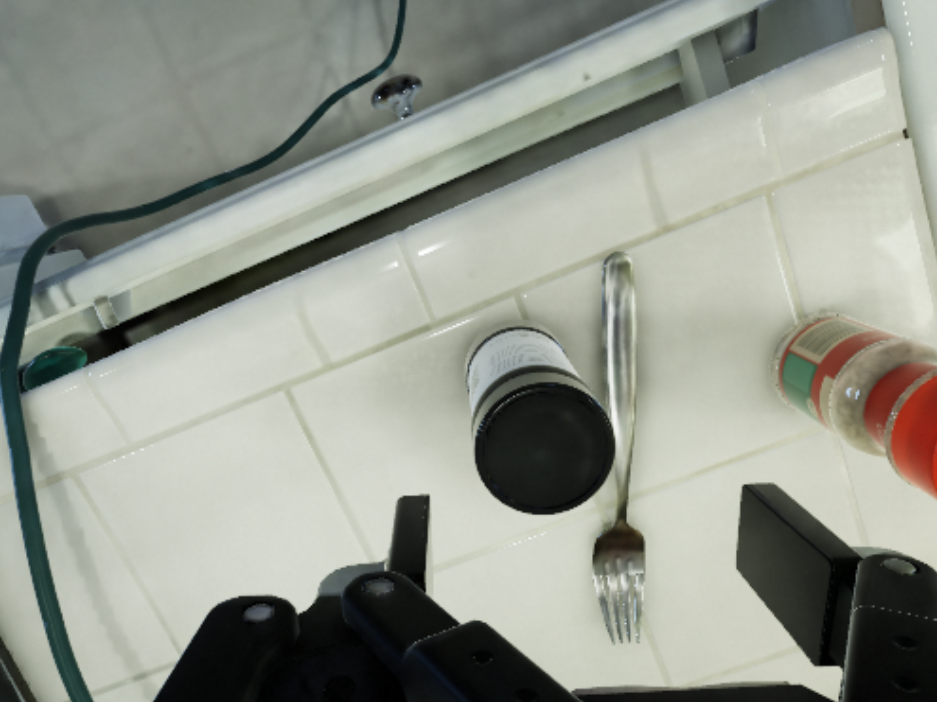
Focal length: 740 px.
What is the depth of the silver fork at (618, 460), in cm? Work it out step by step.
Actual size: about 18.1 cm
Edges: (618, 251), (618, 640)
Size in pixels = 640 - 251 = 389 px
Distance from the camera = focal length * actual size / size in pixels = 740 * 18.1 / 389 = 34.4 cm
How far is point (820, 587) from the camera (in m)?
0.131
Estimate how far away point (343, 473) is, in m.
0.345
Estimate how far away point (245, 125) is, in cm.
116.2
